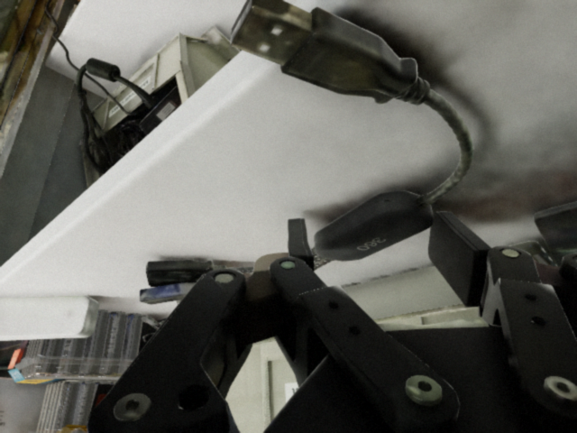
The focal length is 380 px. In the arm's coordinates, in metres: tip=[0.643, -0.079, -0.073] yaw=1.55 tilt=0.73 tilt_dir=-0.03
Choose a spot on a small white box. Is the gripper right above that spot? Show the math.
Small white box: at (41, 317)
Going straight down, the gripper lands at: (364, 221)
Offset right in the picture ≈ -0.205 m
Offset up in the picture ≈ -0.109 m
Picture right, in the arm's axes = (cos(yaw), sin(yaw)) = (cos(1.55), sin(1.55)) = (0.021, 1.000)
Picture up, in the arm's axes = (-sin(yaw), cos(yaw)) = (-1.000, 0.021)
Move = offset right × picture right + offset up × picture up = -0.205 × (0.021, 1.000) + (-0.109) × (-1.000, 0.021) = (0.105, -0.207) m
New position = tip + move = (0.643, -0.079) + (0.105, -0.207) = (0.748, -0.286) m
Length of the move = √(0.105² + (-0.207)²) = 0.232 m
Lined up (within 0.02 m)? 0.232 ≥ 0.02, so no
